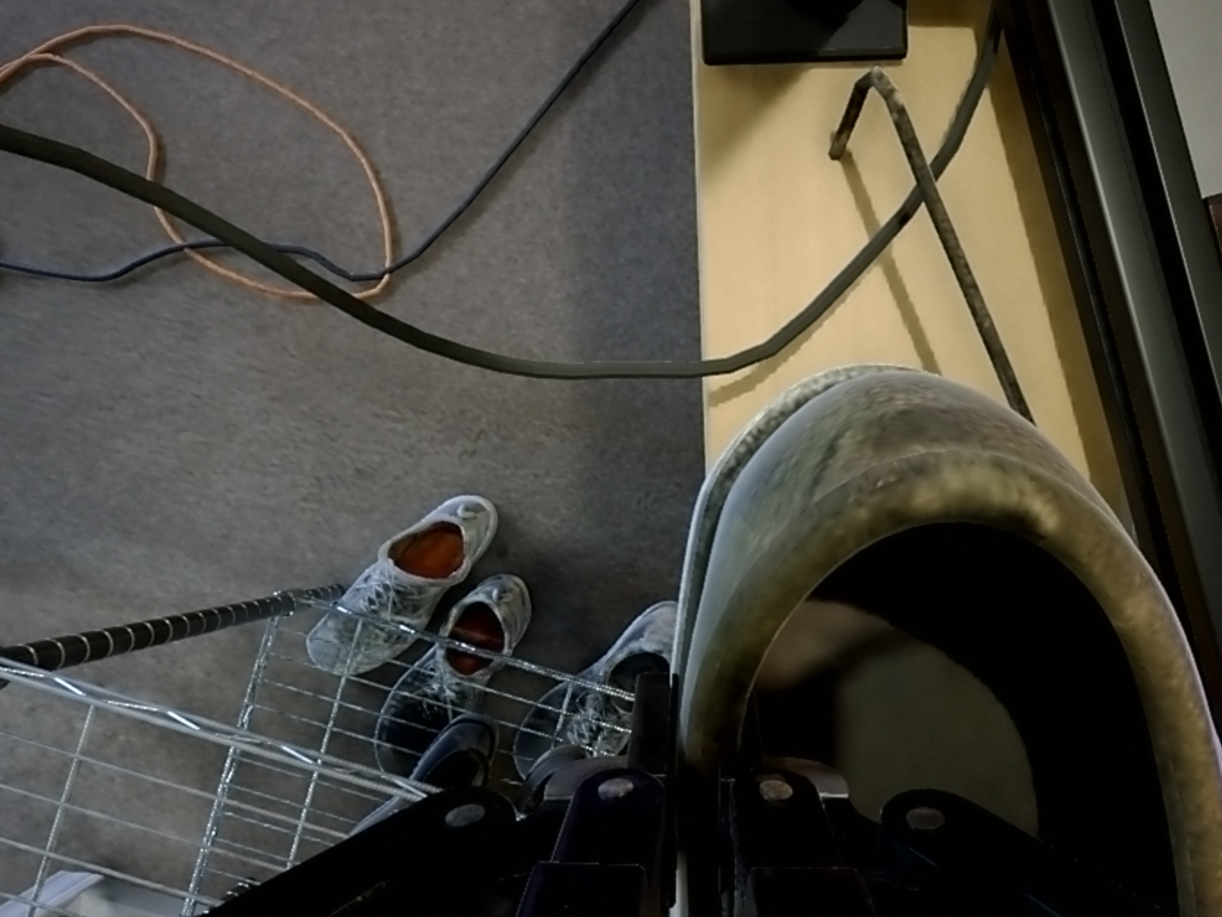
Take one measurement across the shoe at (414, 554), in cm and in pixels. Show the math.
Physical span: about 9.3 cm
Edge pixels: (393, 537), (452, 585)
Span in pixels = sqrt((452 - 393)^2 + (585 - 537)^2) = 76 px
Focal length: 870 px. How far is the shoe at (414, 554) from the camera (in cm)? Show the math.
Distance from the camera = focal length * physical span / span in pixels = 870 * 9.3 / 76 = 106.5 cm
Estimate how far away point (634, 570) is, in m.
1.098
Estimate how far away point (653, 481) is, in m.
1.100
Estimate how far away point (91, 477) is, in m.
1.100
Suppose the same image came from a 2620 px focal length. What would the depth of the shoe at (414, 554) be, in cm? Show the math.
Distance from the camera = focal length * physical span / span in pixels = 2620 * 9.3 / 76 = 320.6 cm
